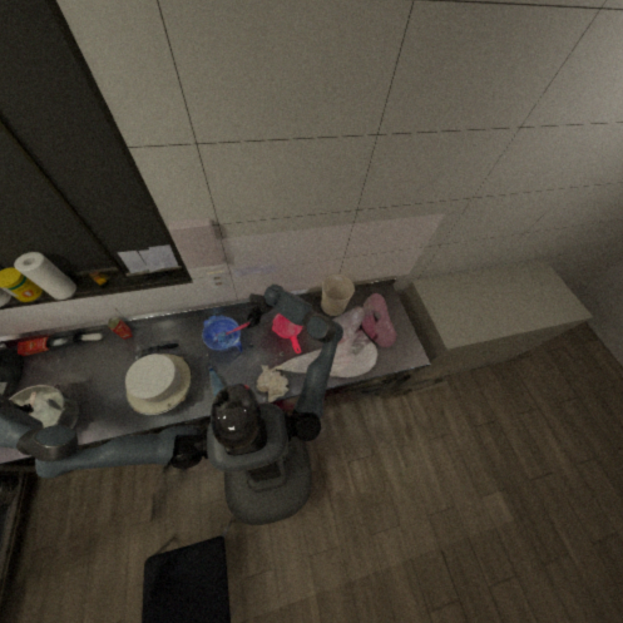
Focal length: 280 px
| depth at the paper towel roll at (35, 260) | 1.13 metres |
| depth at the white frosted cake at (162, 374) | 1.22 metres |
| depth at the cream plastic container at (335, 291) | 1.73 metres |
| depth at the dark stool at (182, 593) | 1.31 metres |
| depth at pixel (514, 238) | 1.78 metres |
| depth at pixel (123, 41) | 0.64 metres |
